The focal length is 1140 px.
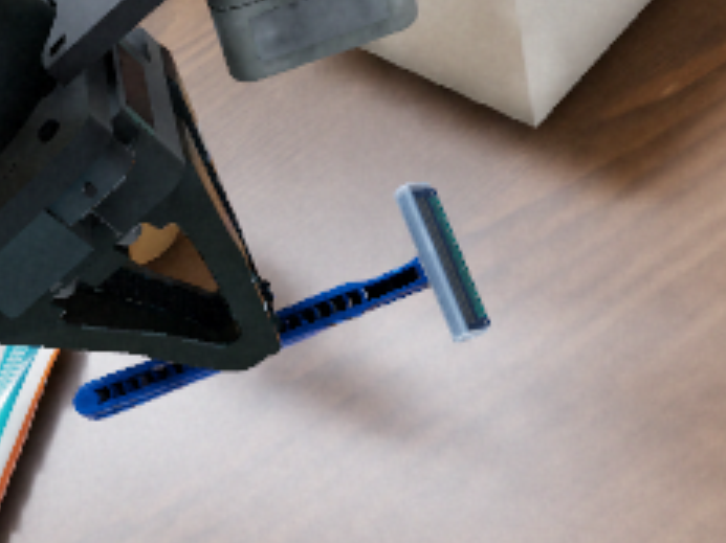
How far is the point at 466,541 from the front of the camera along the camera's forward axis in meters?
0.395

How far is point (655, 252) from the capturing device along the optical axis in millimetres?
439

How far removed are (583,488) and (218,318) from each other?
15.1 cm

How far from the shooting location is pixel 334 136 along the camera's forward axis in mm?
500

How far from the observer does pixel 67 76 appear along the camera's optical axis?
232 mm

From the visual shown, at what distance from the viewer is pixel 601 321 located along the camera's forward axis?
429 millimetres

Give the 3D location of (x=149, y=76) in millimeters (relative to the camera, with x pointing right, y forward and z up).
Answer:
(-48, 258, 44)

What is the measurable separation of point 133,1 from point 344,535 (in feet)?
0.771

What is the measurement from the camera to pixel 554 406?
0.415m

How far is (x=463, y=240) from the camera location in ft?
1.505

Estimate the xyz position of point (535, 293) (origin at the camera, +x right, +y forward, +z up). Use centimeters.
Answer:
(6.1, 44.0, -0.9)

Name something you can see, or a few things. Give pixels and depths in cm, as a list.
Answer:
- blue disposable razor [397, 280]: 31.6 cm
- teal toothpaste tube [7, 422]: 43.6 cm

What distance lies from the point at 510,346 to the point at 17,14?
0.801 ft

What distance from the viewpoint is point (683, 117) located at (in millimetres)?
467
